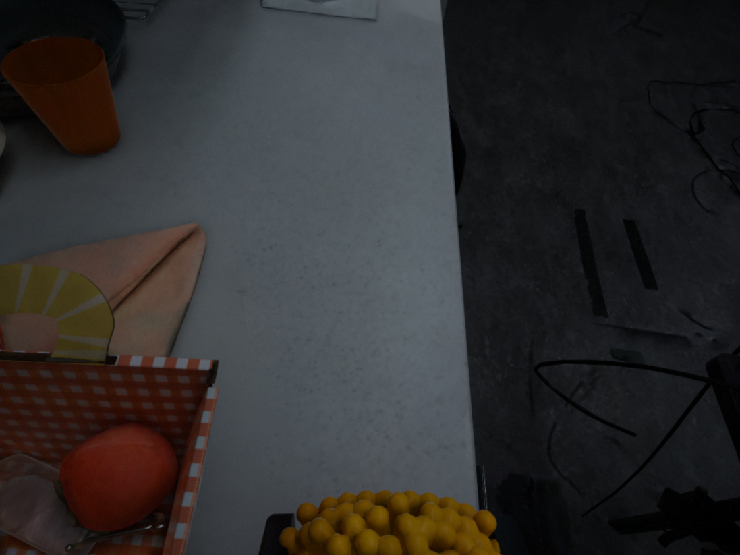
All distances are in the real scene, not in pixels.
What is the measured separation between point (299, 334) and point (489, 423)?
101.6cm

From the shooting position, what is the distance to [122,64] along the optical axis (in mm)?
502

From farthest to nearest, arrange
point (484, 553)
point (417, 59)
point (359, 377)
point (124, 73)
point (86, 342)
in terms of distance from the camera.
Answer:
point (417, 59), point (124, 73), point (359, 377), point (86, 342), point (484, 553)

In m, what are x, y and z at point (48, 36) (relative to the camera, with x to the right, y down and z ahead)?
(-0.373, -0.279, 0.488)

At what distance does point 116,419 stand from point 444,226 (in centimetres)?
30.0

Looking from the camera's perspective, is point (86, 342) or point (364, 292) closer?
point (86, 342)

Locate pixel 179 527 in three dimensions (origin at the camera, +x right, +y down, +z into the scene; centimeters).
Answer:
(-7.2, 9.4, 15.7)

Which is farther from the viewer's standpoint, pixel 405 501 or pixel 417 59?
pixel 417 59

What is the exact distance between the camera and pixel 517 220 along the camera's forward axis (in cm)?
166.9

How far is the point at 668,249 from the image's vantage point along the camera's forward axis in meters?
1.659

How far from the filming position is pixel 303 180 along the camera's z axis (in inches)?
16.53

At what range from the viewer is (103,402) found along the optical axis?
0.210 metres

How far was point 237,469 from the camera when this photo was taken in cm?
26.4

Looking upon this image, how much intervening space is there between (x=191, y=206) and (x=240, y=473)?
0.784ft

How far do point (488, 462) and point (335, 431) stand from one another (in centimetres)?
98.7

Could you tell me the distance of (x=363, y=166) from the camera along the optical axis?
0.441 m

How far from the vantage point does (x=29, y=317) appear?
0.924 ft
